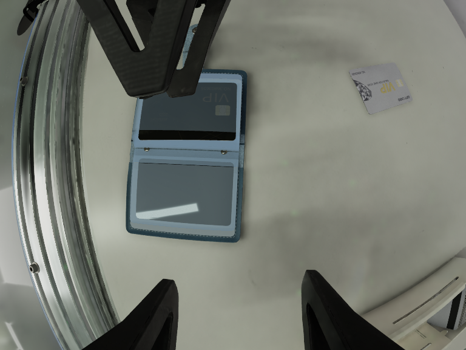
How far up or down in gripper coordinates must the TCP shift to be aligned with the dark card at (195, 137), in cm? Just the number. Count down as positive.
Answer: -3.9
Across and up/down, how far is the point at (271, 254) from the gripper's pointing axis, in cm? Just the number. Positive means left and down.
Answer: -3.5, 5.7
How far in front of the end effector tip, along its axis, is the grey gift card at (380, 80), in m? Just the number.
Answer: 0.163
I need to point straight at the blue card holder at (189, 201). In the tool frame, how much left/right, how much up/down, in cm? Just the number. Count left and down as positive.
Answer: 3.7, 1.1
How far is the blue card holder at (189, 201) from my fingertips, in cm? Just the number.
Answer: 10.3
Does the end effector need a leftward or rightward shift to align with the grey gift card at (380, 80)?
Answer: right
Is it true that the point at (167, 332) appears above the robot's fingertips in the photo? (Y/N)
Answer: N
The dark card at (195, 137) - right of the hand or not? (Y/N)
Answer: N
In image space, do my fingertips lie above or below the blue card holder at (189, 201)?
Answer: below
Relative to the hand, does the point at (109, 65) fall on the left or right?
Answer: left
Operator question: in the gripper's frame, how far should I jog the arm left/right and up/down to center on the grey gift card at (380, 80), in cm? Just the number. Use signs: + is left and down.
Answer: -17.1, -10.1
